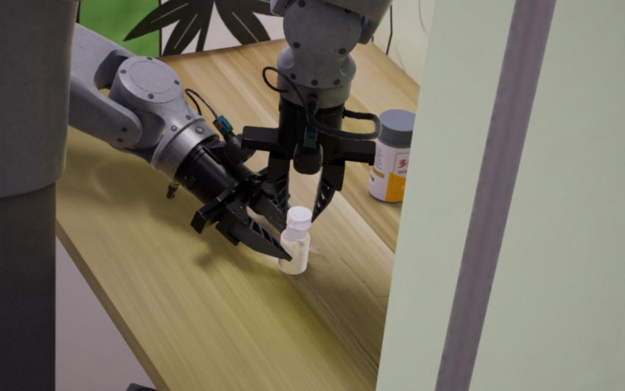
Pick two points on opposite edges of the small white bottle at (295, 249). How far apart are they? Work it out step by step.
Physical span: about 2.8 cm
Edges: (283, 248), (308, 252)
Span in the image = sqrt((308 - 283)^2 + (252 - 248)^2) = 25 px
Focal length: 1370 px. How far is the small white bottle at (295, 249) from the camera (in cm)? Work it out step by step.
Depth = focal length * physical span / span in the image = 1370 * 2.8 / 25 = 153.4 cm
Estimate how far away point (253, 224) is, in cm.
153.0
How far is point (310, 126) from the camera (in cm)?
135.5
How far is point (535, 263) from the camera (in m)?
0.966
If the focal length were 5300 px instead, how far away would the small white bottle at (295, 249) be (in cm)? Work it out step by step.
Depth = focal length * physical span / span in the image = 5300 * 2.8 / 25 = 593.6 cm
